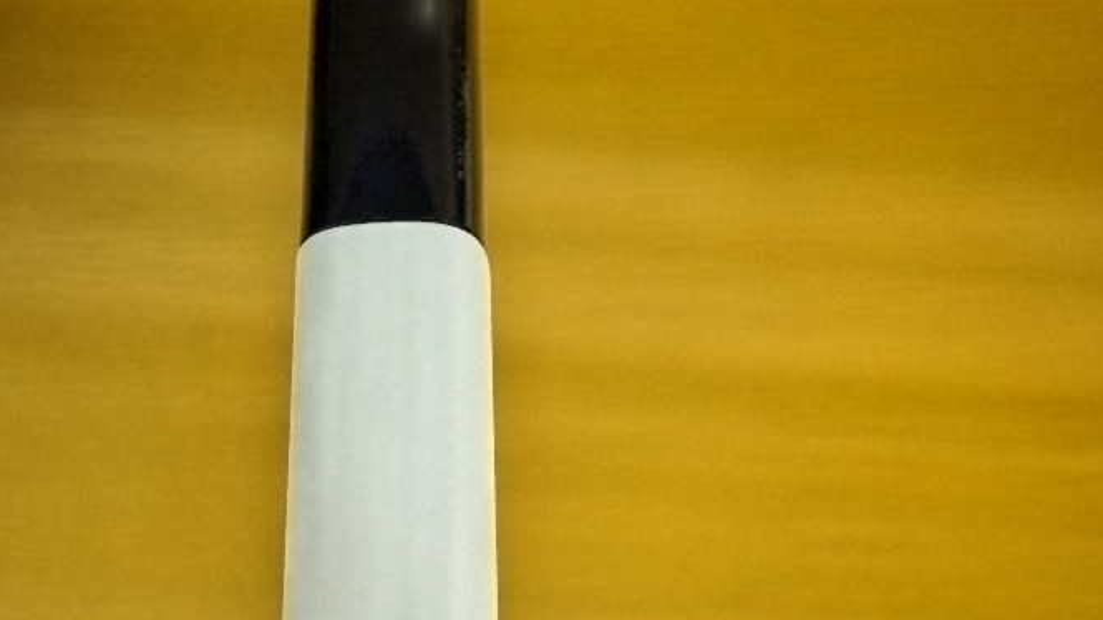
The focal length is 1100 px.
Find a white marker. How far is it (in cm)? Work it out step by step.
Position in the image: (379, 403)
Opposite edges: (284, 587), (497, 587)
Size in pixels = 497 - 284 = 213 px
Real size ≈ 1.7 cm
Depth = focal length * real size / size in pixels = 1100 * 1.7 / 213 = 8.8 cm
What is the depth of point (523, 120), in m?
0.161
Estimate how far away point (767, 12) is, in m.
0.172
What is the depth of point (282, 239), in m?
0.151
